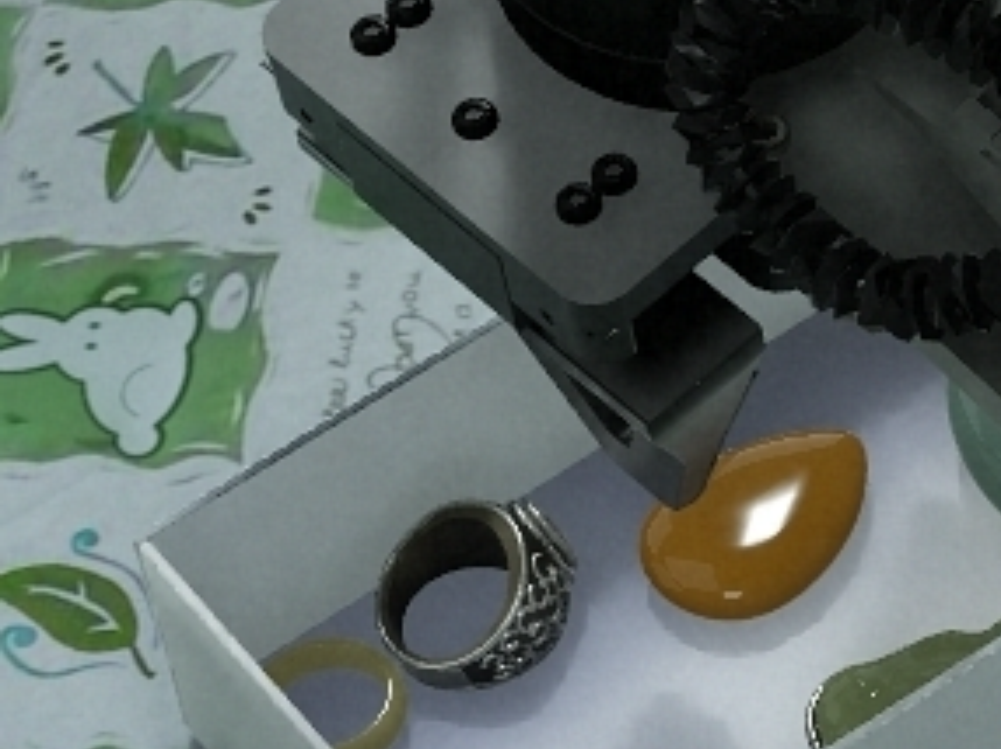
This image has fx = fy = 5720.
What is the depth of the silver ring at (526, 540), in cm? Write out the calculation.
Real size ≈ 2.8 cm
Edges: (375, 593), (570, 593)
Apparent size = 570 − 375 = 195 px
Distance = focal length × real size / apparent size = 5720 × 2.8 / 195 = 82.1 cm
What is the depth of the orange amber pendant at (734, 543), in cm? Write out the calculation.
Real size ≈ 3.8 cm
Edges: (664, 598), (864, 445)
Apparent size = √((864 − 664)² + (598 − 445)²) = 252 px
Distance = focal length × real size / apparent size = 5720 × 3.8 / 252 = 86.3 cm
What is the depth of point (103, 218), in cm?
88.8
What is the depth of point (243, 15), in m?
0.91
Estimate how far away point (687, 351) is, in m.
0.72
